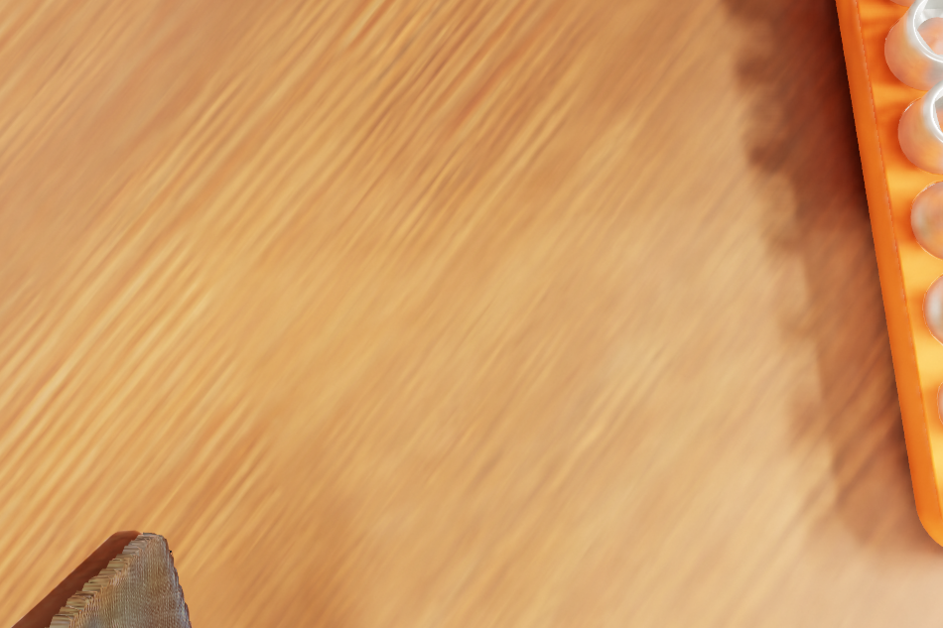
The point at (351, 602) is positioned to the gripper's left.
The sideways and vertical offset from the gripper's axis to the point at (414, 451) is 17 mm to the left and 43 mm down.
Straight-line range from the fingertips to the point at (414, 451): 77 mm.
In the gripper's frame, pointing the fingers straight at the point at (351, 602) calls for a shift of 26 mm to the left and 59 mm down.
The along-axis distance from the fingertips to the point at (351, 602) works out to 47 mm.
